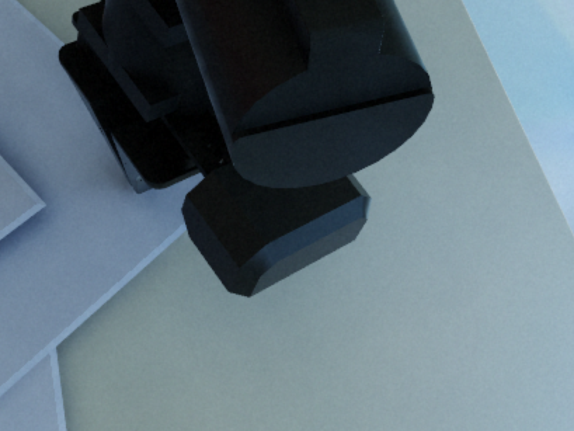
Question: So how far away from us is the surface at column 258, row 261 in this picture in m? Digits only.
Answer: 0.346

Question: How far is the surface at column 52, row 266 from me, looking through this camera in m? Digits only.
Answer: 0.442

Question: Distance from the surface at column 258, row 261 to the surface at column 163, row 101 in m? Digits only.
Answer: 0.067

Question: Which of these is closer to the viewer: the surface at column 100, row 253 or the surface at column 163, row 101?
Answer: surface at column 163, row 101

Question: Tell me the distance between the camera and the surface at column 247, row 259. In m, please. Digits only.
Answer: 0.345

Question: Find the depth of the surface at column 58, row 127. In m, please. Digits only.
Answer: 0.470

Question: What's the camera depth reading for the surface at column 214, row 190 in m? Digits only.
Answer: 0.352

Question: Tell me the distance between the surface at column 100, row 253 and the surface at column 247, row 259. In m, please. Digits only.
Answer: 0.123

